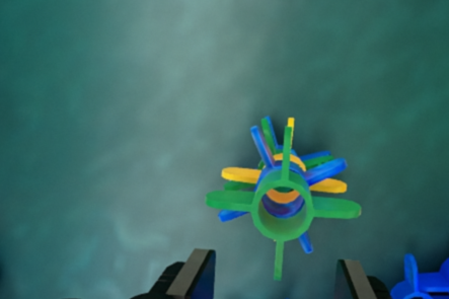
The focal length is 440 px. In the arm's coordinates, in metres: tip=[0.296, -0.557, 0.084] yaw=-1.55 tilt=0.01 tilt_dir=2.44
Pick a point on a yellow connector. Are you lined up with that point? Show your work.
Yellow connector: at (244, 172)
Going straight down, the gripper lands at: (275, 275)
Gap right in the picture ~ -0.017 m
Gap up in the picture ~ 0.027 m
Picture right, in the arm's axes = (cos(yaw), sin(yaw)) = (cos(-1.55), sin(-1.55)) = (0.021, -1.000)
Picture up, in the arm's axes = (-sin(yaw), cos(yaw)) = (1.000, 0.021)
Move = gap right * picture right + gap up * picture up = -0.017 * (0.021, -1.000) + 0.027 * (1.000, 0.021) = (0.027, 0.018) m
Target = tip + move = (0.296, -0.557) + (0.027, 0.018) = (0.323, -0.539) m
Length of the move = sqrt(0.027**2 + 0.018**2) = 0.032 m
Lined up (within 0.02 m)? 0.032 >= 0.02, so no
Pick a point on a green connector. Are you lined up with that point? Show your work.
Green connector: at (281, 228)
Going straight down, the gripper lands at: (275, 275)
Gap right in the picture ~ 0.001 m
Gap up in the picture ~ 0.016 m
Picture right, in the arm's axes = (cos(yaw), sin(yaw)) = (cos(-1.55), sin(-1.55)) = (0.021, -1.000)
Picture up, in the arm's axes = (-sin(yaw), cos(yaw)) = (1.000, 0.021)
Move = gap right * picture right + gap up * picture up = 0.001 * (0.021, -1.000) + 0.016 * (1.000, 0.021) = (0.016, -0.001) m
Target = tip + move = (0.296, -0.557) + (0.016, -0.001) = (0.312, -0.558) m
Length of the move = sqrt(0.016**2 + (-0.001)**2) = 0.016 m
Lined up (within 0.02 m)? 0.016 < 0.02, so yes
